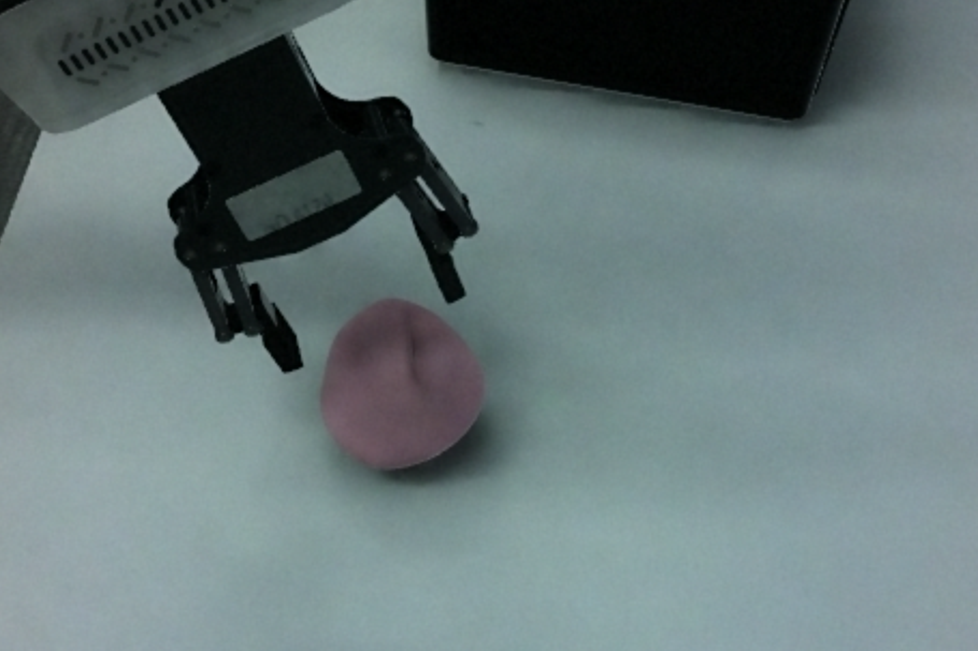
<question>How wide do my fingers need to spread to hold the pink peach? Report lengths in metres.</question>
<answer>0.065</answer>
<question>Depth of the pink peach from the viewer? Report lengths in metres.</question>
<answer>0.536</answer>
